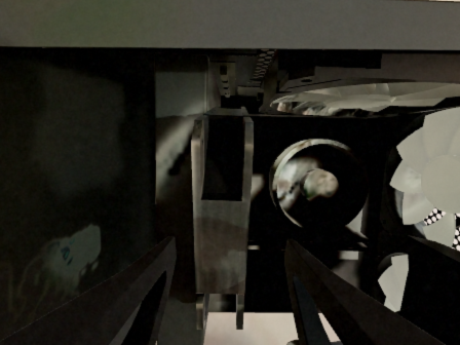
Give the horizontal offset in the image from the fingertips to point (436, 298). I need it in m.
0.12 metres to the right, approximately.
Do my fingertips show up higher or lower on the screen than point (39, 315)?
In the photo, the fingertips appear higher than point (39, 315).
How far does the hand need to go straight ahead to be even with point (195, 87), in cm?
5 centimetres from the fingertips.
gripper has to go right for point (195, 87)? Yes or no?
no
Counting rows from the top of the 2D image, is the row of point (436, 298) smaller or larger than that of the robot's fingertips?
The row number is larger for point (436, 298).
